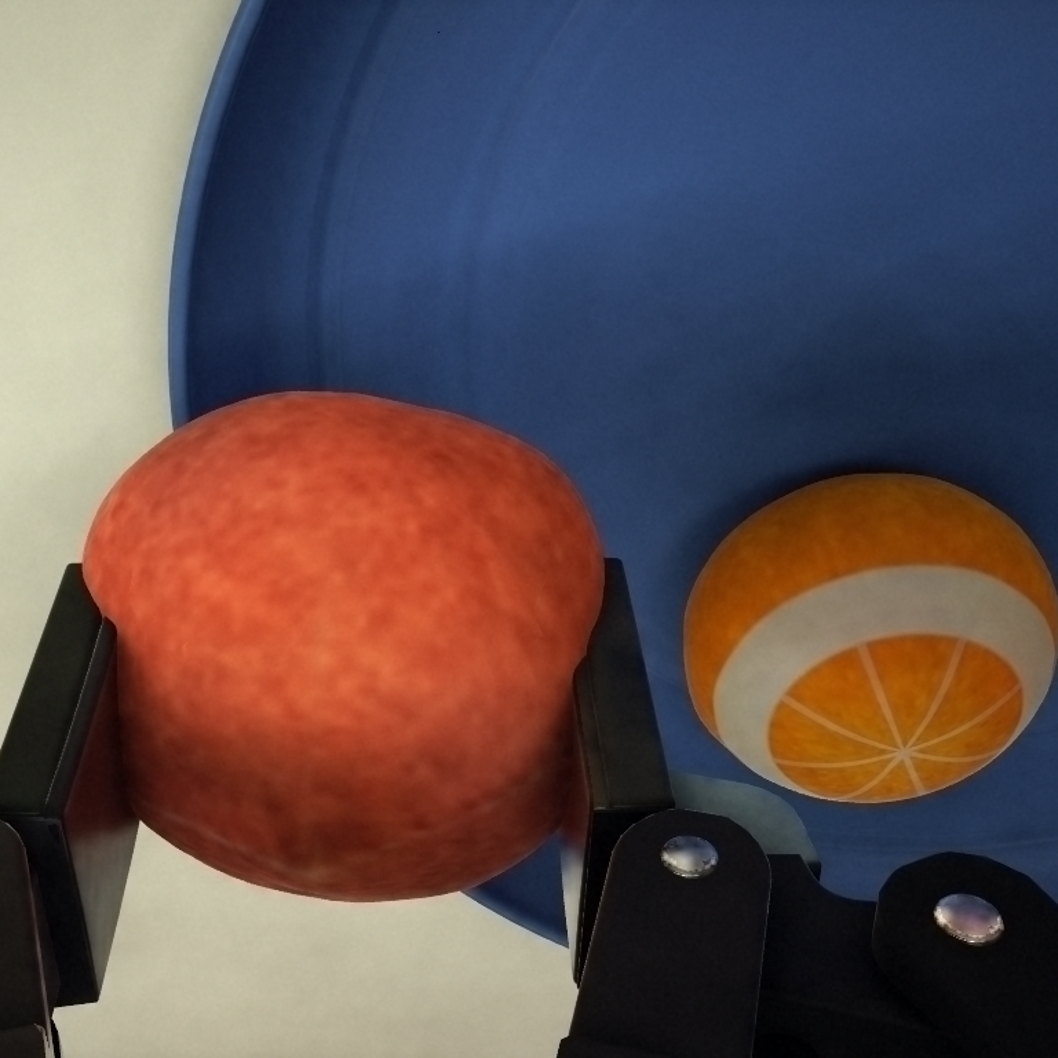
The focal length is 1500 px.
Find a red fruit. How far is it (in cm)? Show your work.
Location: (252, 562)
Opposite edges: (289, 892), (373, 396)
Apparent size = √((373 - 289)² + (892 - 396)²) = 503 px
Actual size ≈ 4.7 cm
Depth = focal length × actual size / apparent size = 1500 × 4.7 / 503 = 14.0 cm
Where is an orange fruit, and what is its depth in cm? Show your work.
Location: (920, 617)
Opposite edges: (873, 473), (873, 803)
Apparent size = 803 - 473 = 330 px
Actual size ≈ 5.1 cm
Depth = focal length × actual size / apparent size = 1500 × 5.1 / 330 = 23.2 cm
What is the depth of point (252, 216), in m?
0.203
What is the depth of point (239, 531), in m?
0.137
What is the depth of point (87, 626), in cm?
14.1
